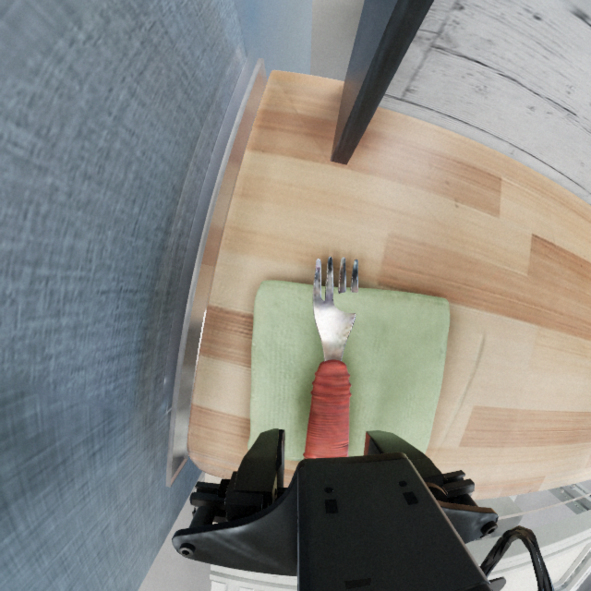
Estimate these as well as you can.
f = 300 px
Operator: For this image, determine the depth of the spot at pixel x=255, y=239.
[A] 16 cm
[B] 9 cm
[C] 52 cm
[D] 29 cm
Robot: [A]
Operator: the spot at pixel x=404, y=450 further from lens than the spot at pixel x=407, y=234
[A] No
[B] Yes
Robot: [A]
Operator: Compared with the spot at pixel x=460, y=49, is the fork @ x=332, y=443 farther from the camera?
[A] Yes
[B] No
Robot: [A]
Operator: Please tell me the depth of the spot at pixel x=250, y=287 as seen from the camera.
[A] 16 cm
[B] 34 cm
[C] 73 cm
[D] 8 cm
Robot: [A]
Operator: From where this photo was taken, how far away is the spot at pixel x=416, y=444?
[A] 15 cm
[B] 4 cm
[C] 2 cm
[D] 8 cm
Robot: [A]
